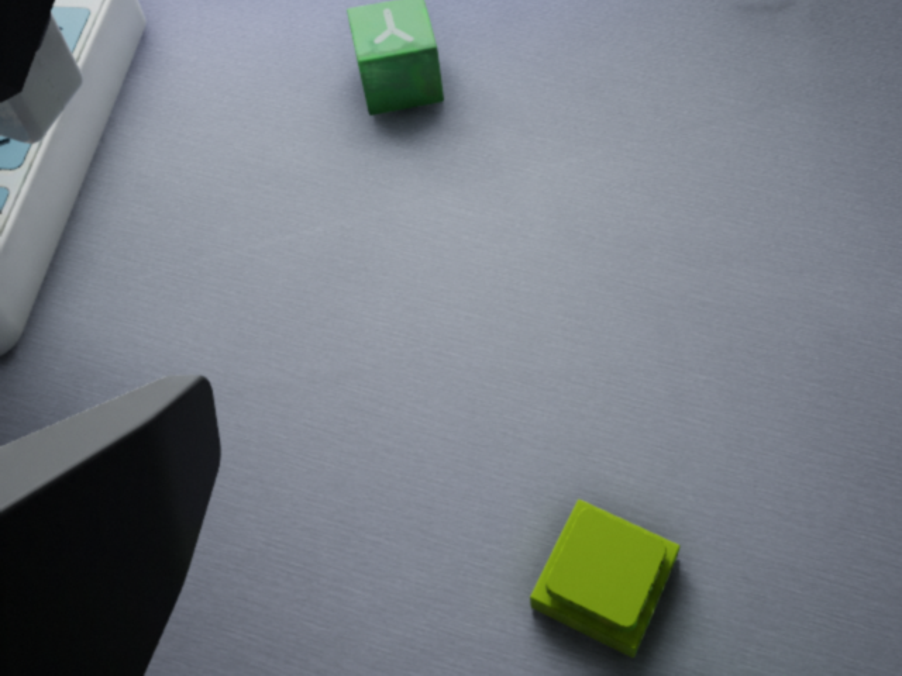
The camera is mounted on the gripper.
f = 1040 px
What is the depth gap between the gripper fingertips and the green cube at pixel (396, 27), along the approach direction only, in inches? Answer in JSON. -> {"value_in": 11.4}
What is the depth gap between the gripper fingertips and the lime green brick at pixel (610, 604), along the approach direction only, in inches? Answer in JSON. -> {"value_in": 5.2}
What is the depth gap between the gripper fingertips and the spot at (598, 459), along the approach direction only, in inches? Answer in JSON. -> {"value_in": 7.0}
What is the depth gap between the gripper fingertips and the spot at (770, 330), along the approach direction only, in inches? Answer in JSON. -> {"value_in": 8.5}
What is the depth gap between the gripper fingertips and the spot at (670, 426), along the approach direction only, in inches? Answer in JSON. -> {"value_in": 7.4}
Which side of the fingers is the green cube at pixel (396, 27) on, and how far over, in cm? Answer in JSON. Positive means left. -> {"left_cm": 6.5}
